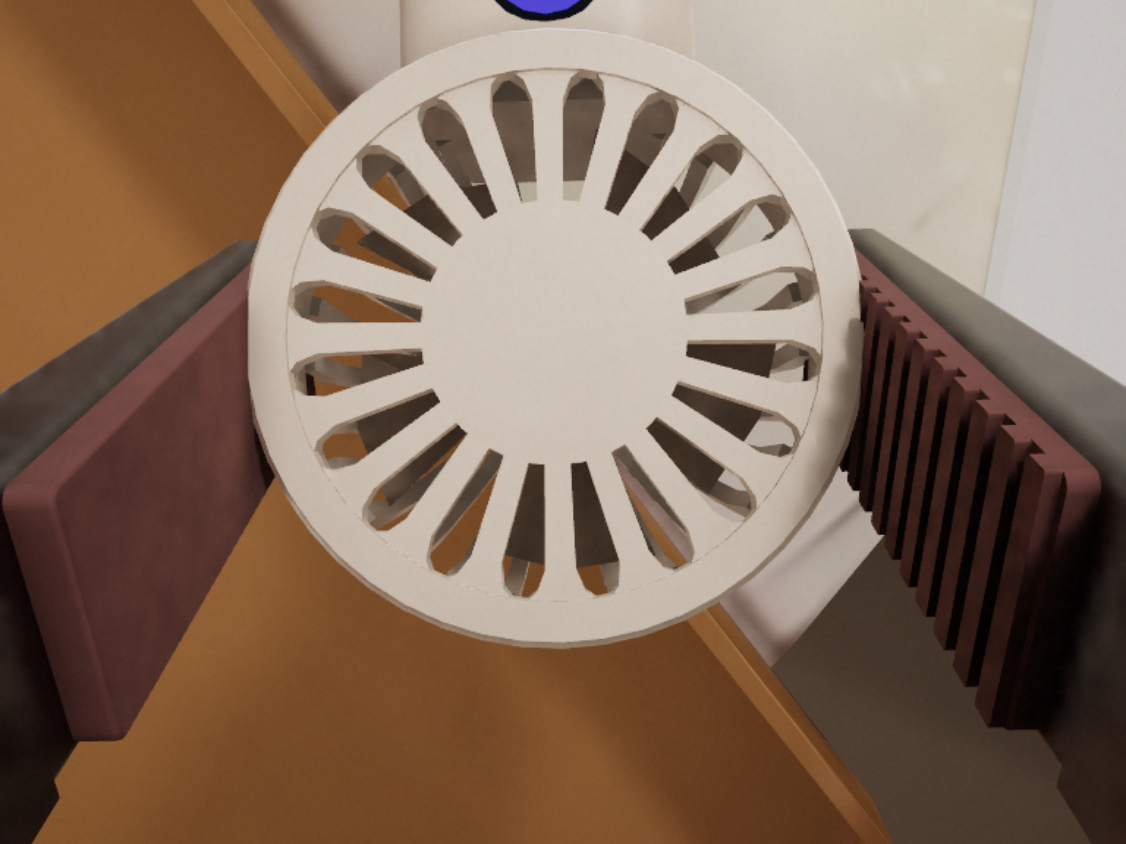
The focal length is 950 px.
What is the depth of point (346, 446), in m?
0.232
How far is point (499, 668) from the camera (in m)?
0.235
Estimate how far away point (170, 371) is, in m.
0.073
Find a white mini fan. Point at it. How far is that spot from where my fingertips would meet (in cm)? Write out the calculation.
Where the fingertips would meet: pixel (556, 312), depth ≈ 11.4 cm
White mini fan: pixel (493, 304), depth ≈ 9.0 cm
Forward = object depth - fingertip depth = 9.0 - 11.4 = -2.4 cm
Right of the fingertips ≈ -0.6 cm
Down from the fingertips ≈ 0.2 cm
Straight-line distance = √(forward² + right² + down²) = √((-2.4)² + (-0.6)² + 0.2²) = 2.5 cm
